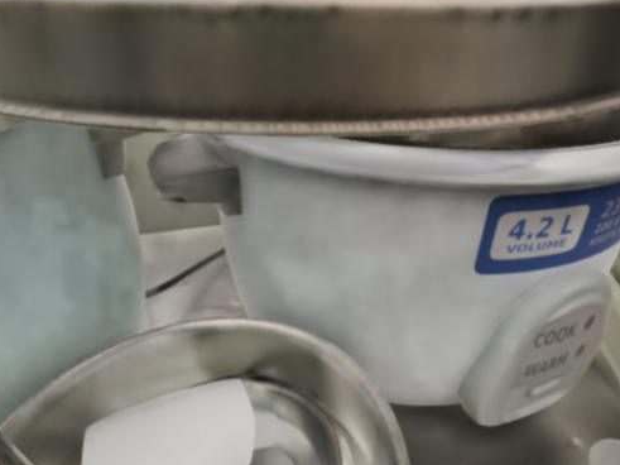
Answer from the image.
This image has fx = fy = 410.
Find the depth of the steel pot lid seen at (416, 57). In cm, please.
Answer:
Around 11.0 cm
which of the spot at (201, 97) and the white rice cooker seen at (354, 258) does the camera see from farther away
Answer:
The white rice cooker seen at (354, 258)
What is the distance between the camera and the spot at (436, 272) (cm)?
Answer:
Around 22.2 cm
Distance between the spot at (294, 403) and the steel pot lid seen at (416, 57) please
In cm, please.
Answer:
Around 23.0 cm
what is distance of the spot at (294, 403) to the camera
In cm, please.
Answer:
Around 26.7 cm
